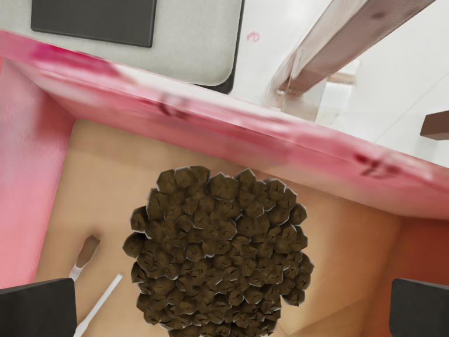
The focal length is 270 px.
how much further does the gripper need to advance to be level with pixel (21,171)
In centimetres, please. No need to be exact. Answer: 4 cm
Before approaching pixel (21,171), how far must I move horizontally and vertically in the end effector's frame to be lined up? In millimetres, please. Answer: left by 84 mm, then up by 28 mm
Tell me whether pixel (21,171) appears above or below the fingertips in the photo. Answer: above
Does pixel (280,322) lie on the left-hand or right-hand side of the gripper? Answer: right
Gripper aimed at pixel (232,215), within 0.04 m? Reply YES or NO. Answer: YES
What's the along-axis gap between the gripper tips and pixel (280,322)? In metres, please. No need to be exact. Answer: 0.08 m
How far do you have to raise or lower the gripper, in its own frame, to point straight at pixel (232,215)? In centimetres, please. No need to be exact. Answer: up by 2 cm
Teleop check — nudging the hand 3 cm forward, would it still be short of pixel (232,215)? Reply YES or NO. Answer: NO
